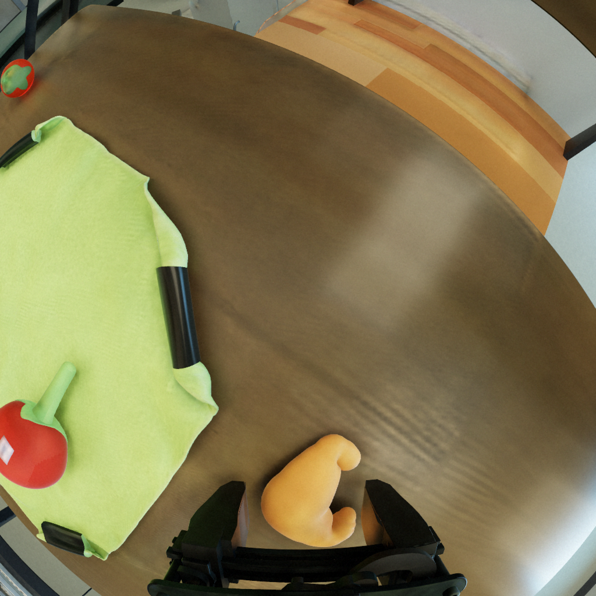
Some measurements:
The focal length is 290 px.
Relative to the gripper's current aim, how far over and up or down is the spot at (197, 144)? (Unit: centimetres) Answer: 5.8 to the left, then 18.1 up
whats the distance to the spot at (591, 448) from the gripper fingers
(Unit: centimetres) Leave out the unit. Answer: 22.5
how far ahead along the gripper direction is the spot at (197, 144)
(Unit: centimetres) Leave out the unit. Answer: 1.0
lateral/vertical alignment correction for the spot at (267, 475)
(Unit: centimetres) Answer: 1.9 to the left, then 0.9 up
I'd like the distance from the camera to the spot at (267, 475). (Unit: centimetres) Leave out the unit. Answer: 12.7
